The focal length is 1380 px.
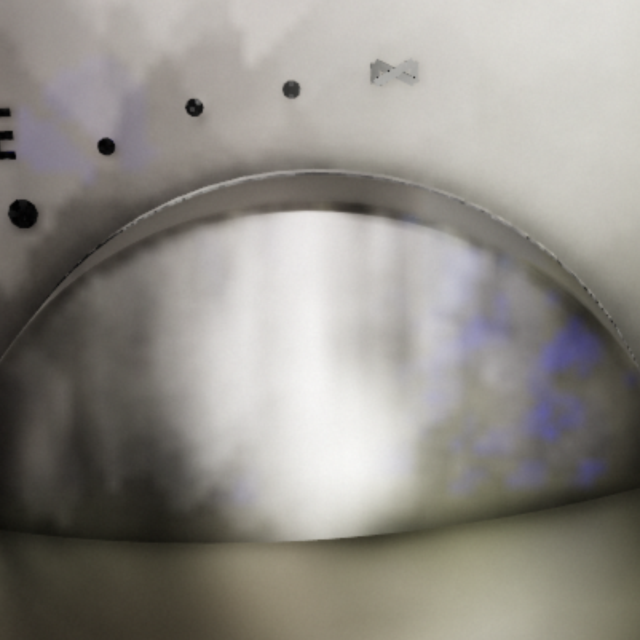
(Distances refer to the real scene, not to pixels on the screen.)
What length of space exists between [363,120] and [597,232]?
1.9 cm

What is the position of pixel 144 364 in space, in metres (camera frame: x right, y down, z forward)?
(-0.011, 0.003, 0.087)

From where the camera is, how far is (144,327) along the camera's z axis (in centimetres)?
8.7

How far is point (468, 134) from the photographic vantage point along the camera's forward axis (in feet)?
0.32

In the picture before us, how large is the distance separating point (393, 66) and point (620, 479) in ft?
0.11

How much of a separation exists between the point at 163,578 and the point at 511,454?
0.076ft

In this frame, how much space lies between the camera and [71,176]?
0.10 meters

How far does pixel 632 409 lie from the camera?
0.09 metres

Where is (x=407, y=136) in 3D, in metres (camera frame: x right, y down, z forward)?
(0.006, -0.013, 0.098)

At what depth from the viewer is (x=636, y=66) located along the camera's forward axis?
0.10m

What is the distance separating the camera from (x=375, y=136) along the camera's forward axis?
0.10m

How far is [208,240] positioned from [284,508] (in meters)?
0.02

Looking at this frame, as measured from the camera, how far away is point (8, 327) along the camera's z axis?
10.4 centimetres

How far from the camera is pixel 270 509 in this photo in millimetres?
86

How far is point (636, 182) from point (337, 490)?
0.03 meters

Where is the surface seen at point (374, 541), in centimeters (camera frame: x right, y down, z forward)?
(0.3, 1.4, 8.5)

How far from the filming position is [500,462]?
8.7cm
